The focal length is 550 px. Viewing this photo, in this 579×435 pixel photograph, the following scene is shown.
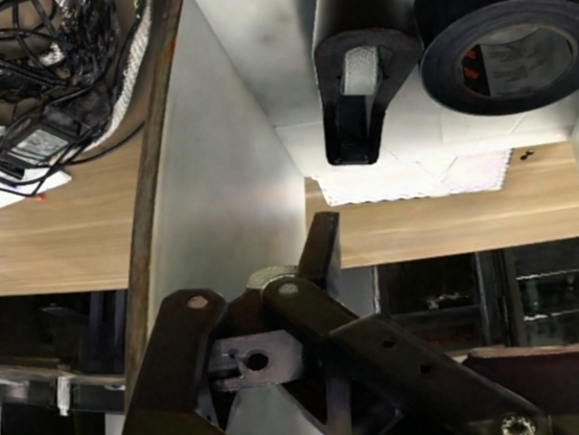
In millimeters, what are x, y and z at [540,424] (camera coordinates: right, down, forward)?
(35, 30, 69)

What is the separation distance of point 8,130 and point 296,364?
47.7 cm

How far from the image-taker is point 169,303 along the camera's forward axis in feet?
0.366

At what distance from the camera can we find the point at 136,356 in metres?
0.244

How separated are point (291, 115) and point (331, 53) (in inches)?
7.06

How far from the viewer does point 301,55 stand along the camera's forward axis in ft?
1.296

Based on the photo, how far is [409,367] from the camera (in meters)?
0.084

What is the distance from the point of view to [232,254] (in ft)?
1.188

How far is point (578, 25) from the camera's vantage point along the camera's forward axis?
279 millimetres

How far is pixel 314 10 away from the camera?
34.9cm

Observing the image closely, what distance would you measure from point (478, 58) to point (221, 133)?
0.190 meters

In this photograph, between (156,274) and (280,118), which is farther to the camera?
(280,118)

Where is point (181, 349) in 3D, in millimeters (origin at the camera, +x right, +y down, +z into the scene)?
(-20, 24, 98)

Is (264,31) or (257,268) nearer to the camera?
(264,31)

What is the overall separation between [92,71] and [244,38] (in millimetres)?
125

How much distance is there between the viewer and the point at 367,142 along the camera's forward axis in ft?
1.326

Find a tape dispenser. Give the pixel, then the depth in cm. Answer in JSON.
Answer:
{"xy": [352, 96], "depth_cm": 36.0}

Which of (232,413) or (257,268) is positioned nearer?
(232,413)
